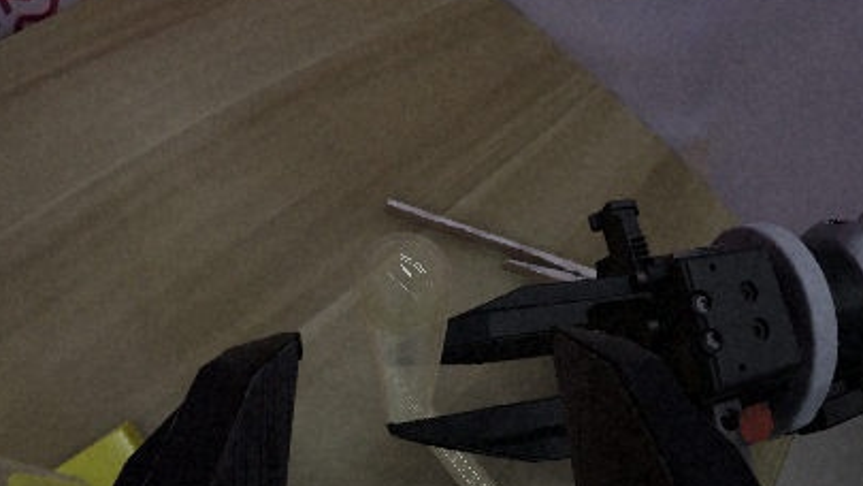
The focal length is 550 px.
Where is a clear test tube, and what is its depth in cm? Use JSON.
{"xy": [414, 305], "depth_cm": 6.7}
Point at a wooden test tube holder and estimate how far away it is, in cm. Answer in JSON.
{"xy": [542, 269], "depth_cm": 31.6}
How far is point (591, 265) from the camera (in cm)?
34.2
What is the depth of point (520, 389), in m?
0.28
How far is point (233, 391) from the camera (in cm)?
6.2
